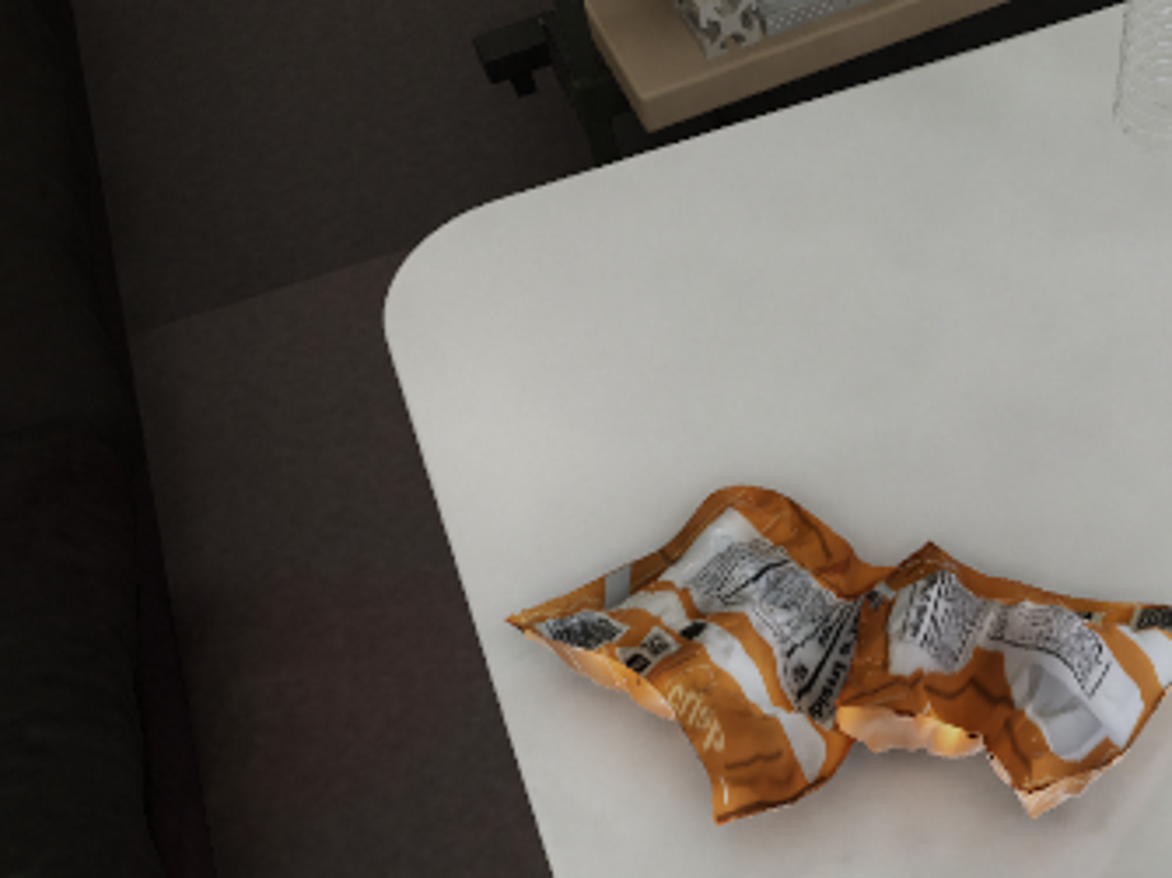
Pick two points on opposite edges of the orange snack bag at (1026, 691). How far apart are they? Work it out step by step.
True size ~ 11.4 cm
Opposite edges: (854, 649), (1147, 721)
Apparent size = sqrt((1147 - 854)**2 + (721 - 649)**2) = 302 px
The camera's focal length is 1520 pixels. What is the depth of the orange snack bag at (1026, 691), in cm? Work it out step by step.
Depth = focal length * true size / apparent size = 1520 * 11.4 / 302 = 57.4 cm
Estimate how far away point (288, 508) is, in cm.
171.3
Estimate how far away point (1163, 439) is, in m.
0.701
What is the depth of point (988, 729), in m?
0.579
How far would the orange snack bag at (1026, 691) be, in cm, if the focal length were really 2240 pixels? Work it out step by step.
Depth = focal length * true size / apparent size = 2240 * 11.4 / 302 = 84.6 cm
